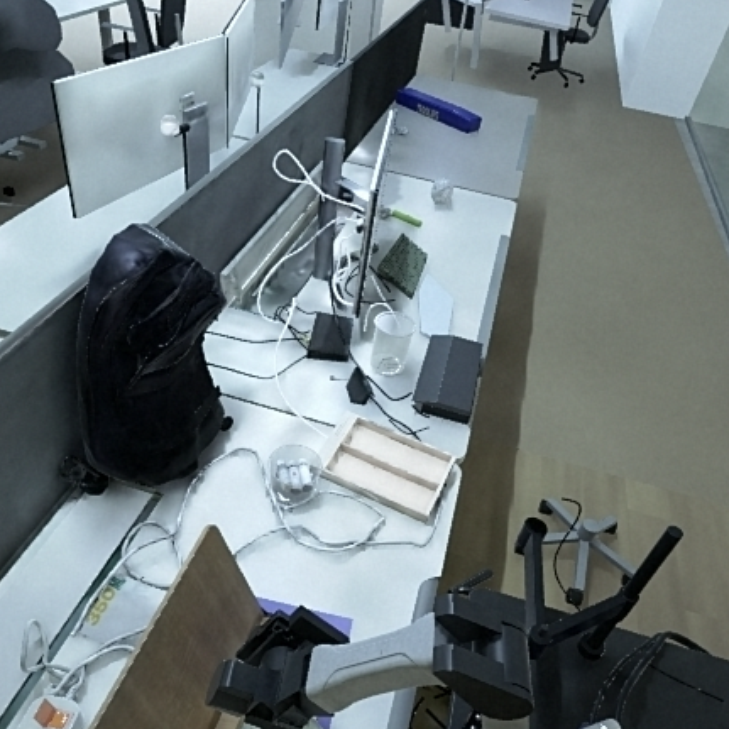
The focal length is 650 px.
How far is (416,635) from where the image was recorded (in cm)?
70.0

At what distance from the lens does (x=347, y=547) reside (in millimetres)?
1265

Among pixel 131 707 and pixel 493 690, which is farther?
pixel 131 707

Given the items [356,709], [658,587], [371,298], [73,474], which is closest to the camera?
[356,709]

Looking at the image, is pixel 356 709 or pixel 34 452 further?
pixel 34 452

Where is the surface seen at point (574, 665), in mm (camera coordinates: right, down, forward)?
(372, 535, 1132)

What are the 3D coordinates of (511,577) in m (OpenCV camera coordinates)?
(0.490, 0.712, 2.140)

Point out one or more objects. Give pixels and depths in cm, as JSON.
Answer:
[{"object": "black backpack", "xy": [144, 361], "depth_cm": 113.5}, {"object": "brown wooden board", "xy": [151, 709], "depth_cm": 83.0}, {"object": "dark grey flat box", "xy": [445, 391], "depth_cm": 163.1}]

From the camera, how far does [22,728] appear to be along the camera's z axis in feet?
2.992

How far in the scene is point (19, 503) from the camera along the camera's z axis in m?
1.154

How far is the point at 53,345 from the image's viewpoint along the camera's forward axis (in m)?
1.130

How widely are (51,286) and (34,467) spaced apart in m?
0.842

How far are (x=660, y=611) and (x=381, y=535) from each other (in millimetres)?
1314

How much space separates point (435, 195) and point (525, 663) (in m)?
2.140

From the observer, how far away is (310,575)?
4.013ft

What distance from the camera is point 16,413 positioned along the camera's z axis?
1076 millimetres

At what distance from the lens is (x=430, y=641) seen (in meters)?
0.682

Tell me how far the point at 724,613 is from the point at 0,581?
2.159 metres
